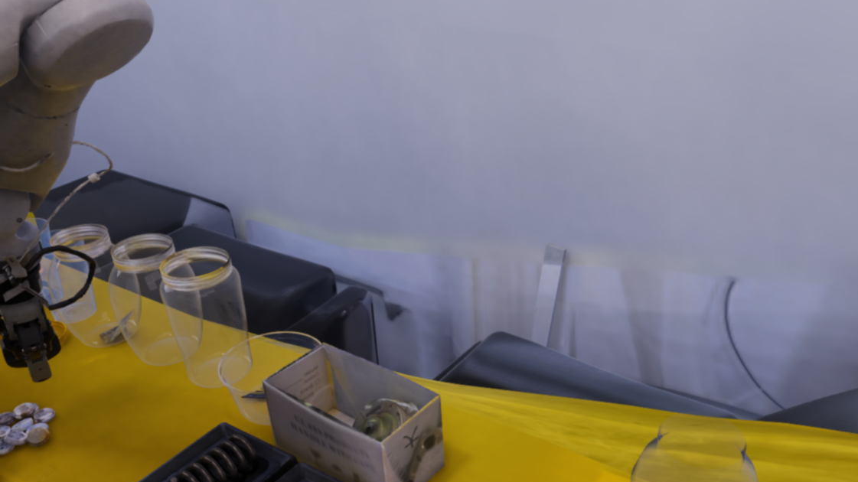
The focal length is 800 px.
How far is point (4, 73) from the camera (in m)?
0.568
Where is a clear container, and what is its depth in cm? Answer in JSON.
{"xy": [704, 467], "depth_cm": 81.7}
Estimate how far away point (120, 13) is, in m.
0.578
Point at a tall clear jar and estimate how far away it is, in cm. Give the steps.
Location: (200, 333)
Opposite edges: (171, 328), (244, 304)
Apparent span = sqrt((244 - 171)**2 + (328 - 304)**2) = 77 px
True span ~ 9.6 cm
Depth = focal length * true span / apparent span = 800 * 9.6 / 77 = 99.7 cm
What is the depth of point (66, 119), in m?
0.708
